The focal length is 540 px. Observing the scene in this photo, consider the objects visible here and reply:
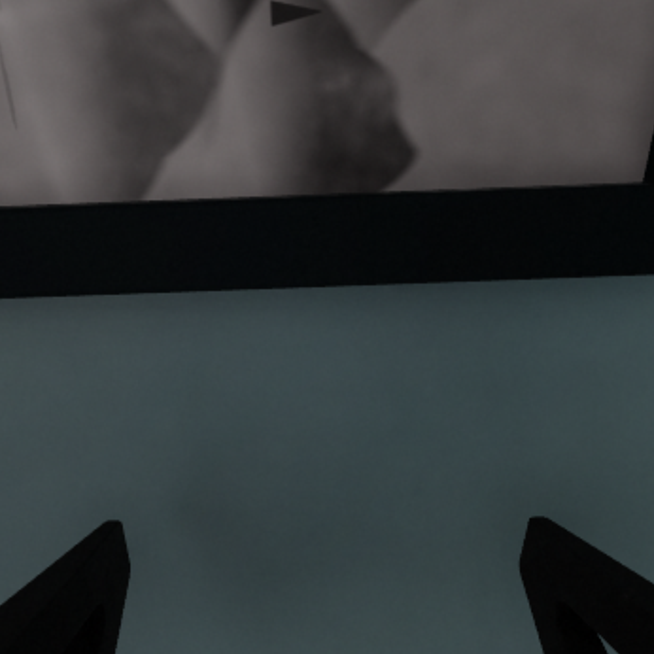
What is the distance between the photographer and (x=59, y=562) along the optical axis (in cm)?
8.3

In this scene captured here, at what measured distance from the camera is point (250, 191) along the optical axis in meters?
0.09

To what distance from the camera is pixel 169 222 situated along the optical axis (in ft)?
0.29

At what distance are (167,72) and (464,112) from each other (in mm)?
48

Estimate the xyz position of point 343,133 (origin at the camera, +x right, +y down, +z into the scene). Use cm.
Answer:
(0.2, -3.1, 9.0)

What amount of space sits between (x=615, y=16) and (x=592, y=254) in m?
0.04

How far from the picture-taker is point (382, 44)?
0.281ft

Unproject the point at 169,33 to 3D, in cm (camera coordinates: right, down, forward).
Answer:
(-2.4, -4.5, 8.2)

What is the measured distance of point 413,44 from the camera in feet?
0.28

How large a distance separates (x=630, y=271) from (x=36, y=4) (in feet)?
0.34

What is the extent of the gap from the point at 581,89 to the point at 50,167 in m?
0.09

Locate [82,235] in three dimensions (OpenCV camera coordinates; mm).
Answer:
(-41, -15, 87)

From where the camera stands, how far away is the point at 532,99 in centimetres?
9.1

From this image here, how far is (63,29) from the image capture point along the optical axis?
0.08 meters

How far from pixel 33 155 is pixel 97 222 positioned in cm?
1.5

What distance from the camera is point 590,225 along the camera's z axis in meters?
0.10

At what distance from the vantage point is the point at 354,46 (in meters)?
0.09

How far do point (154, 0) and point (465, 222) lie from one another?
0.194 ft
